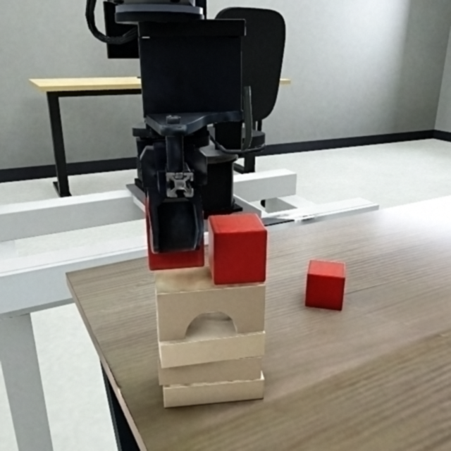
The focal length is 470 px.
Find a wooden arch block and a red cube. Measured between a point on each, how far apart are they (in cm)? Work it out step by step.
Wooden arch block: pixel (175, 293), depth ≈ 24.8 cm
Red cube: pixel (237, 252), depth ≈ 24.9 cm
Gap in the image plane ≈ 3.9 cm
Depth gap = 24.9 - 24.8 = 0.1 cm
Distance = √(gap in the image plane² + depth gap²) = √(3.9² + 0.1²) = 3.9 cm
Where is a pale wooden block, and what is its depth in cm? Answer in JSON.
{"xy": [195, 373], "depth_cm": 26.8}
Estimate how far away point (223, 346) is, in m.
0.262
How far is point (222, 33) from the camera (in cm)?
20.4
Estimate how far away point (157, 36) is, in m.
0.200
